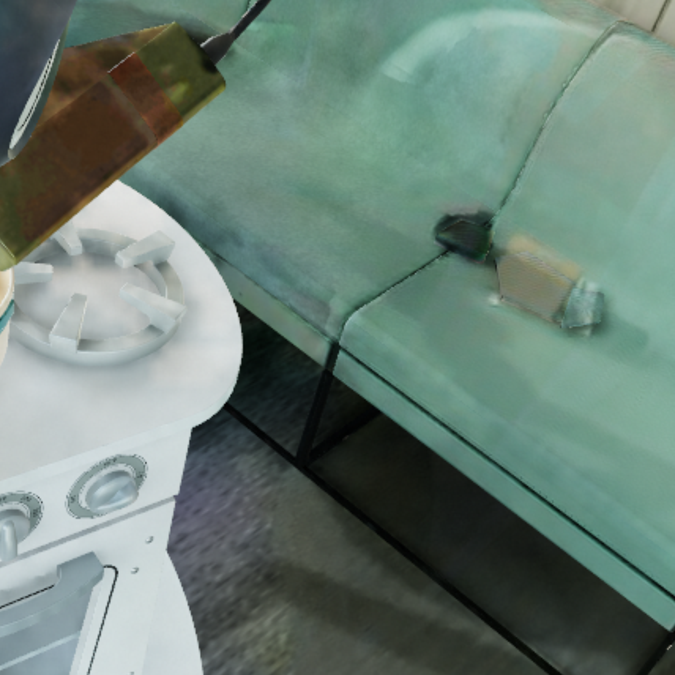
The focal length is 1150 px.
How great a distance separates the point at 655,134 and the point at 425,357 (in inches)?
24.25

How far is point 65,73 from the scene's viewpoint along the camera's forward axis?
477 millimetres

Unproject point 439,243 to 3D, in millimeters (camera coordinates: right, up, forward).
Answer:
(199, 183, 2277)

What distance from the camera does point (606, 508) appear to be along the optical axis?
6.161 ft

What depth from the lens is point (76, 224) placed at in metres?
0.847

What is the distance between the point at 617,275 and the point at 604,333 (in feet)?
0.454

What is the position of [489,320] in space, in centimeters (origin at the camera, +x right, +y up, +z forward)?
(28.1, 3.0, 214.9)

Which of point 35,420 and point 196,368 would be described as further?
point 196,368

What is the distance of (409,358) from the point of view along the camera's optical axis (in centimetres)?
203.6

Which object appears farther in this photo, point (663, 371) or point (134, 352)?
point (663, 371)

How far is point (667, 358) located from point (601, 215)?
0.308 metres

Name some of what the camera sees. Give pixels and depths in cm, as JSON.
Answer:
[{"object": "small grey-teal block", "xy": [589, 305], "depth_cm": 221.9}, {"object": "small dark block", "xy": [478, 245], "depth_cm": 226.6}]

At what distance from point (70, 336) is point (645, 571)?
4.523 feet

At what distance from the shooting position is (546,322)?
7.154ft

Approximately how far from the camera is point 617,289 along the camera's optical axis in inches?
88.88

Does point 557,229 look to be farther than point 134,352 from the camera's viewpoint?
Yes

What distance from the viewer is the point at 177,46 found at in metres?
0.502

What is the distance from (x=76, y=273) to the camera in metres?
0.806
